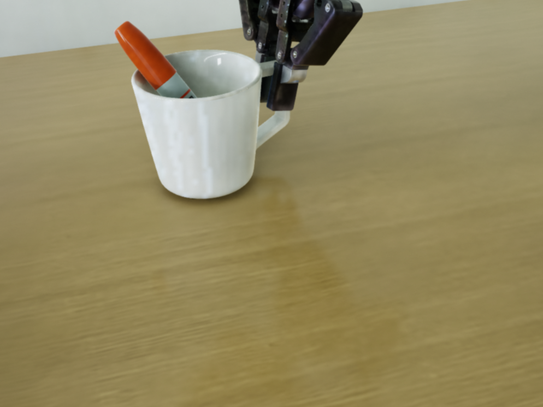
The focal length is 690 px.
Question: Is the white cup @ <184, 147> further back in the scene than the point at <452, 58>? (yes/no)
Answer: No.

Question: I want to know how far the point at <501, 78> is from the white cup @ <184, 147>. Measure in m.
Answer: 0.375

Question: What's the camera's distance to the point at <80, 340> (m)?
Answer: 0.408

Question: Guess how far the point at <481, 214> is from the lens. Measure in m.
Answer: 0.504

